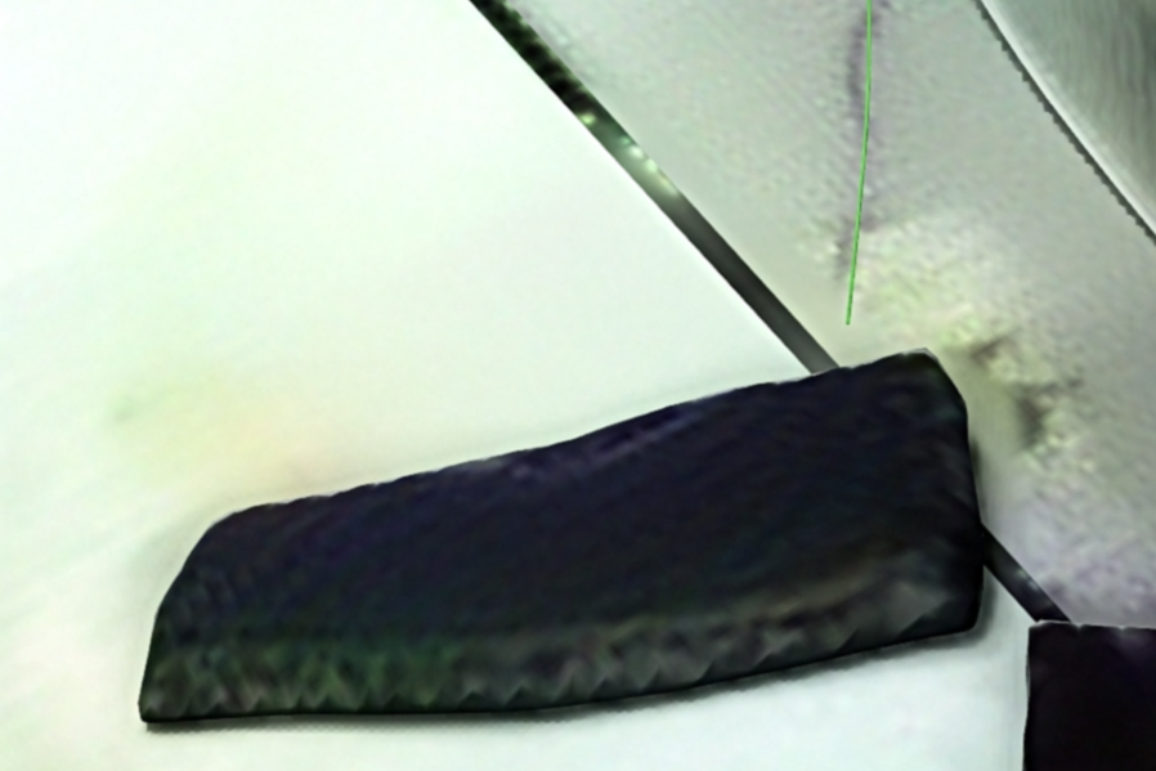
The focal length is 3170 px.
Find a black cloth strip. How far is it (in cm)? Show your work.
Location: (865, 469)
Edge pixels: (148, 657), (974, 483)
Span in the image = √((974 − 148)² + (657 − 483)²) = 844 px
True span ≈ 7.6 cm
Depth = focal length × true span / span in the image = 3170 × 7.6 / 844 = 28.5 cm
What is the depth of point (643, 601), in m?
0.286
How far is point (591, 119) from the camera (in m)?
0.327
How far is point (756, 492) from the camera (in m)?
0.292
